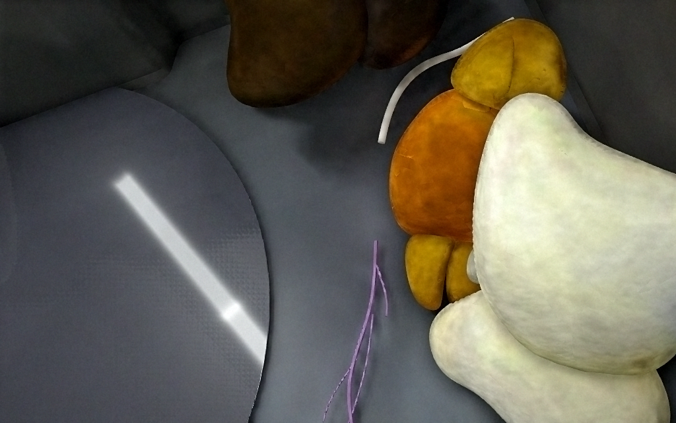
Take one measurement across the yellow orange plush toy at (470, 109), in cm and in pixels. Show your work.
True size: about 5.7 cm
Opposite edges: (405, 264), (510, 18)
Size in the image = sqrt((510 - 405)^2 + (264 - 18)^2) = 267 px
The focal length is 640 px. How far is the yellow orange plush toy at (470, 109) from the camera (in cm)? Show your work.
Distance = focal length * true size / size in the image = 640 * 5.7 / 267 = 13.7 cm
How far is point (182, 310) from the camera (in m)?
0.16
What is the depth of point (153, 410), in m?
0.15
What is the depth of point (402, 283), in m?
0.15
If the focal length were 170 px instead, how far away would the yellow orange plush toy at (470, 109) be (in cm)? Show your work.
Distance = focal length * true size / size in the image = 170 * 5.7 / 267 = 3.6 cm
